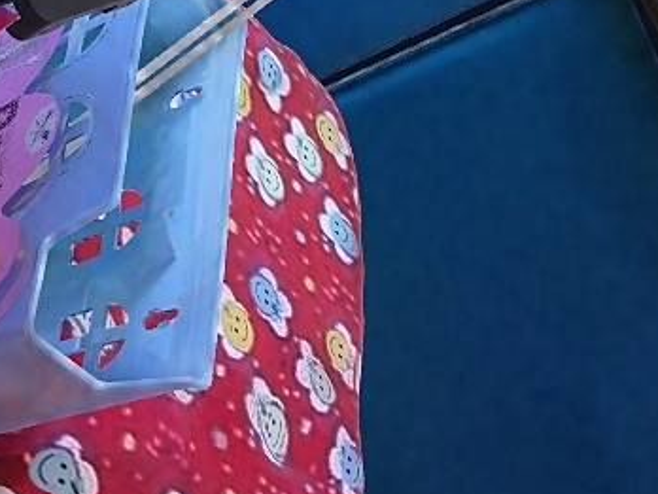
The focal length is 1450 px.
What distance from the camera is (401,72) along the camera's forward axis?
45.47 inches

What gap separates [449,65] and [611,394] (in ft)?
0.995

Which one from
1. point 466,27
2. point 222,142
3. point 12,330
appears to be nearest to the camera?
point 12,330

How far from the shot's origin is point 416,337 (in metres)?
1.240

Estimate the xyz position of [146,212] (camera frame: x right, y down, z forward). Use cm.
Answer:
(-7.9, -1.5, 62.3)

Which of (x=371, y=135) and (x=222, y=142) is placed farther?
(x=371, y=135)

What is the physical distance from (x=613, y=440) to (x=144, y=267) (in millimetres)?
702

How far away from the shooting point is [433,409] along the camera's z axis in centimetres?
126.0

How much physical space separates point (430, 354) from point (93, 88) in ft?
2.284

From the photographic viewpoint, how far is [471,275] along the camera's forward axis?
47.30 inches

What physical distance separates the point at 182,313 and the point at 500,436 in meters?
0.716

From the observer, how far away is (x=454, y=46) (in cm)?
113.2

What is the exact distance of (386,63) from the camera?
1.155 metres

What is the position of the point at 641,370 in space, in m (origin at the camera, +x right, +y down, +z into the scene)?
(0.253, 0.099, 1.183)

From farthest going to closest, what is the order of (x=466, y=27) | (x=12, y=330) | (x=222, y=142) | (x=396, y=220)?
(x=396, y=220) → (x=466, y=27) → (x=222, y=142) → (x=12, y=330)

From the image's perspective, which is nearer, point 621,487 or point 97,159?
point 97,159

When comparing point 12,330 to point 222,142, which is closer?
point 12,330

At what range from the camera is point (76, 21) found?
2.059 feet

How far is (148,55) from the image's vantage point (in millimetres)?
682

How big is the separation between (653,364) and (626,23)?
281 mm

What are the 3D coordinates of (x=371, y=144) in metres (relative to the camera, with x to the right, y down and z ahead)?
(0.035, -0.084, 1.187)

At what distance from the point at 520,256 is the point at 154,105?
0.574 meters

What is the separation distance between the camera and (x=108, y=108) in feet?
1.880
